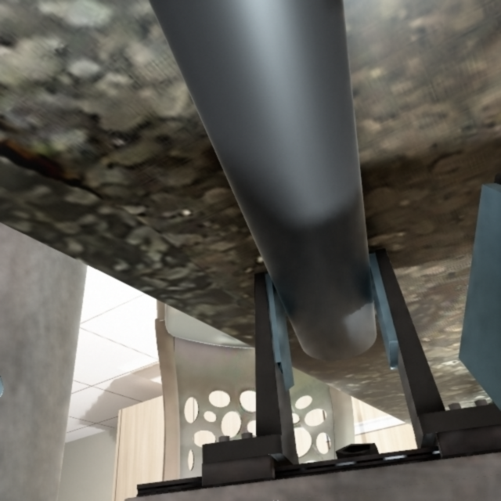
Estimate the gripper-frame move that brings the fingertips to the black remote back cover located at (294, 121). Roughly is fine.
2 centimetres to the right, 2 centimetres up and 6 centimetres forward.
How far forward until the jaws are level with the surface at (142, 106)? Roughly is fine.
Roughly 7 centimetres.
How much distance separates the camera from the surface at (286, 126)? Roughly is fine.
That's 12 centimetres.
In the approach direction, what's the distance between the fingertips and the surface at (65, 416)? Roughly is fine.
Looks like 18 centimetres.
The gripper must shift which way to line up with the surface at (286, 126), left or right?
It's right for the surface at (286, 126).
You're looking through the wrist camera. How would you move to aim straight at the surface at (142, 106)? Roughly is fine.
That's 2 centimetres to the left and 2 centimetres up.
